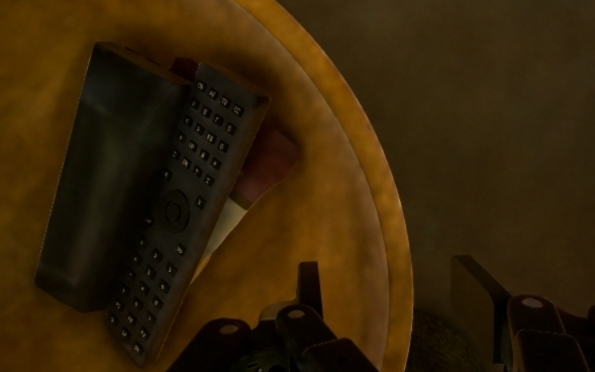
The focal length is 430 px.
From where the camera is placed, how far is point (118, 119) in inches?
8.54

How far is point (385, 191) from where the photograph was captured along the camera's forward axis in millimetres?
138

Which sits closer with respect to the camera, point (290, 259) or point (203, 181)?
point (203, 181)

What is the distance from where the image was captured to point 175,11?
8.05 inches

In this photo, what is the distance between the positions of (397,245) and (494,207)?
0.605ft

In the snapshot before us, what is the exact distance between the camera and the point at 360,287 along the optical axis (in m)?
0.210

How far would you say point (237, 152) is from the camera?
0.215m

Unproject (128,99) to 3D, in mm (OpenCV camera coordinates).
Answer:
(-85, -43, 215)

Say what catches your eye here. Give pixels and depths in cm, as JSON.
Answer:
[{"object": "black rectangular box", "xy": [133, 95], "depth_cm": 21.4}, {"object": "remote", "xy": [165, 274], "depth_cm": 24.6}]

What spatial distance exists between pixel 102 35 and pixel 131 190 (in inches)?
3.33

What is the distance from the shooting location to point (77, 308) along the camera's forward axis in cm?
26.3

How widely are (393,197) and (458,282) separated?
0.046 metres

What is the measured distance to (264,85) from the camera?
23.1 centimetres

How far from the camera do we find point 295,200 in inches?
10.48

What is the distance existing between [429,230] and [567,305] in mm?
117

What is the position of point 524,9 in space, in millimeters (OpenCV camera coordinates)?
(129, -100, 247)

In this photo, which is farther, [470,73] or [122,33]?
[470,73]

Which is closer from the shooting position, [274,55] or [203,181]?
[274,55]
